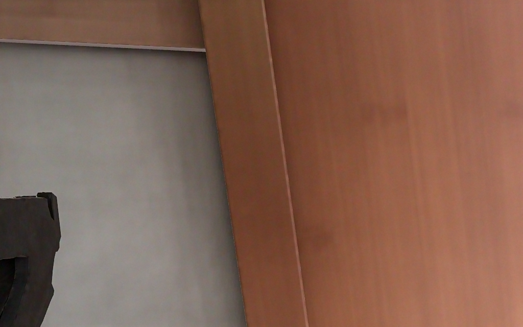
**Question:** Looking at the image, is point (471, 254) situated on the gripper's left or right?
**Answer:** Right

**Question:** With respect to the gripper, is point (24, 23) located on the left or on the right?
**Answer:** Left

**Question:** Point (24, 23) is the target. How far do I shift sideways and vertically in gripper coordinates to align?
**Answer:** Left: 7.5 cm and up: 3.1 cm

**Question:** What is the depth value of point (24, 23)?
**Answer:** About 14.8 cm

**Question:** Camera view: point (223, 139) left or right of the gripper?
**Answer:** Left

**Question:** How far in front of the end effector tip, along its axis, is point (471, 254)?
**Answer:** About 4.4 cm

